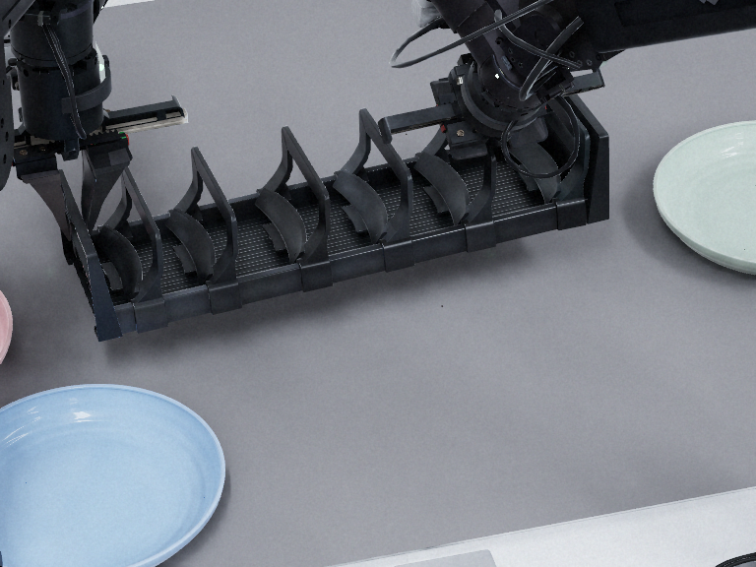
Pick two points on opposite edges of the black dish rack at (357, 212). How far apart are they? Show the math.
Real size ≈ 41.1 cm
Edges: (66, 258), (609, 148)
Size in the image = sqrt((609 - 66)^2 + (258 - 148)^2) = 554 px
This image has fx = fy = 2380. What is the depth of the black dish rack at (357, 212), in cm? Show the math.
Distance = focal length * real size / size in the image = 2380 * 41.1 / 554 = 176.6 cm
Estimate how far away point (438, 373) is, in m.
1.767
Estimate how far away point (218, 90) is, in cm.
207.5
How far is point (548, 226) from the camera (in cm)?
179.9
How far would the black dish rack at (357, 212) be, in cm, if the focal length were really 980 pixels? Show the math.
Distance = focal length * real size / size in the image = 980 * 41.1 / 554 = 72.7 cm
